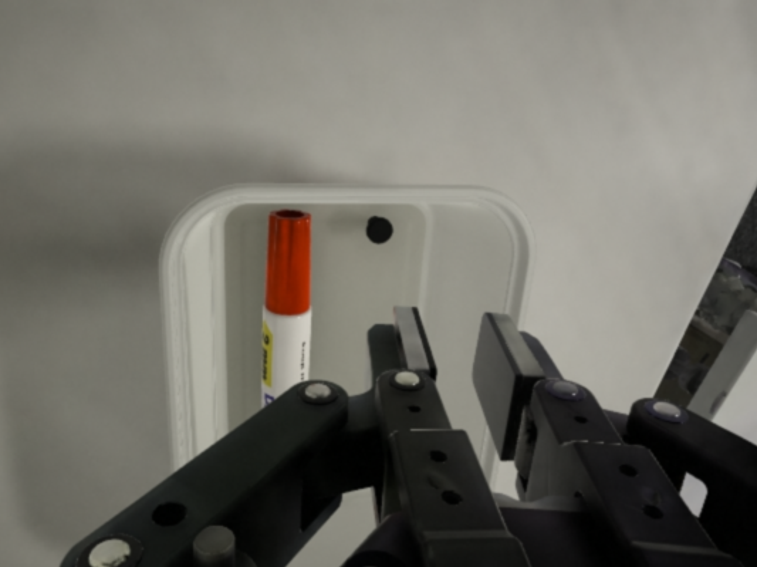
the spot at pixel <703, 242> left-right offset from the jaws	right 0.13 m
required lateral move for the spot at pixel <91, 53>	left
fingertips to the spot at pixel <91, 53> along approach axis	0.06 m
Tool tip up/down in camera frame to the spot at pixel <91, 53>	up
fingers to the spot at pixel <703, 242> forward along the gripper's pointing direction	0.11 m
